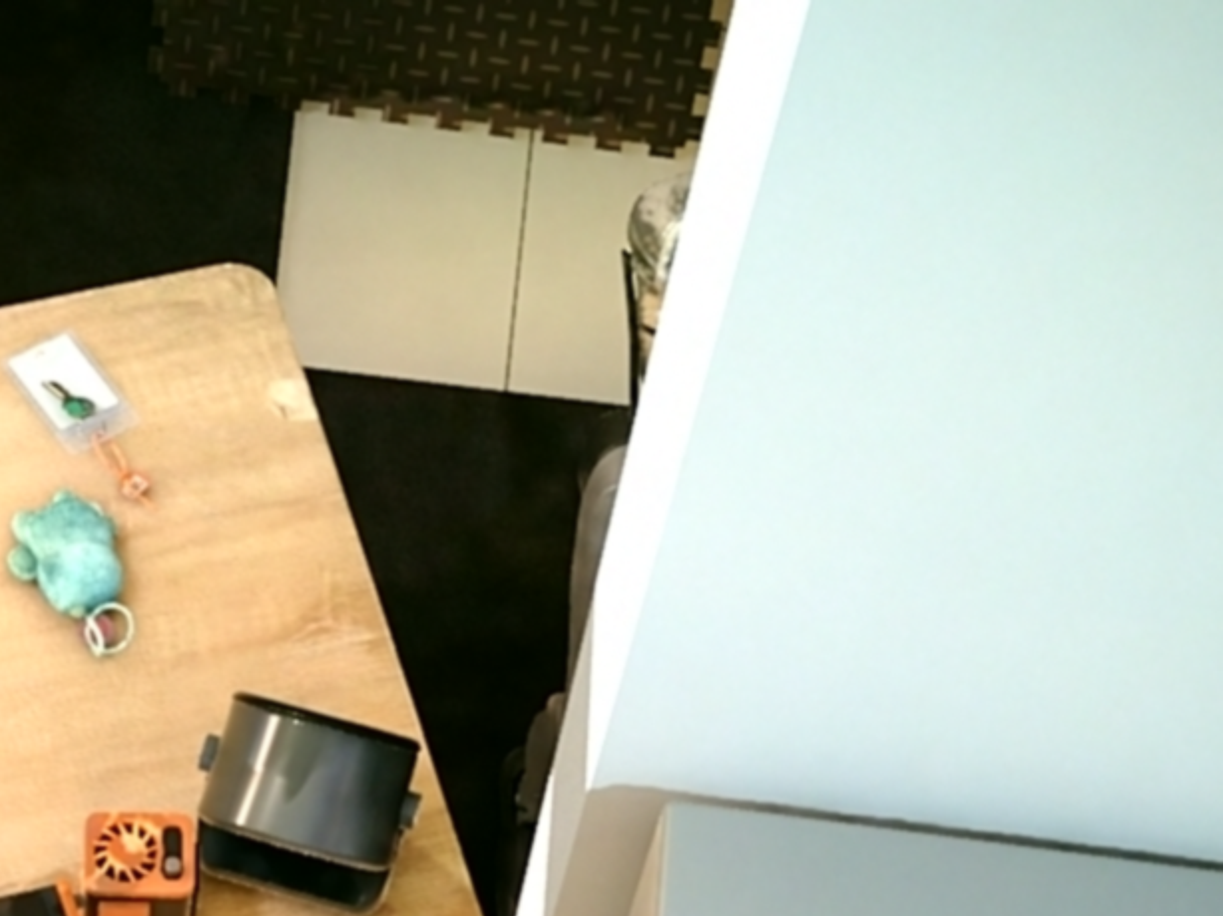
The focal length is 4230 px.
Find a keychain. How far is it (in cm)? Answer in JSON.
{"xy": [46, 375], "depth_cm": 337.6}
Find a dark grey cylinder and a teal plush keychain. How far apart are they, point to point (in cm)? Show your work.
Dark grey cylinder: at (299, 811), depth ≈ 302.9 cm
Teal plush keychain: at (64, 574), depth ≈ 325.9 cm
Offset across the image ≈ 24.7 cm
Depth offset = 325.9 - 302.9 = 23.0 cm
Distance = √(offset across the image² + depth offset²) = √(24.7² + 23.0²) = 33.8 cm
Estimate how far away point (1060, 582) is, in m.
2.280
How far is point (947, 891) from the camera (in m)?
2.484
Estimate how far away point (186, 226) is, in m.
4.375
